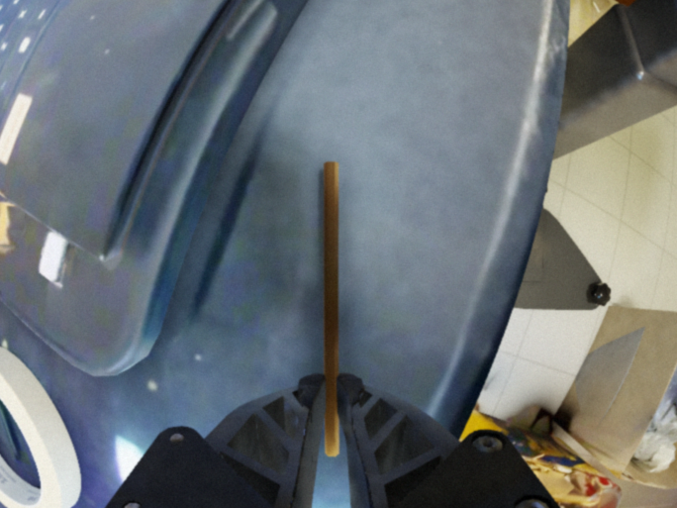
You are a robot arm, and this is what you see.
far object the spot at pixel (663, 371) vs the thin brown stick @ (331, 173): the spot at pixel (663, 371)
the white tape roll @ (47, 452) observed depth: 108 mm
direct distance the thin brown stick @ (331, 173)–the white tape roll @ (47, 452): 174 mm
the spot at pixel (0, 84) z-depth: 101 mm
measured depth of the spot at pixel (179, 109): 114 mm
lens-to-spot at pixel (639, 2) distance: 239 mm
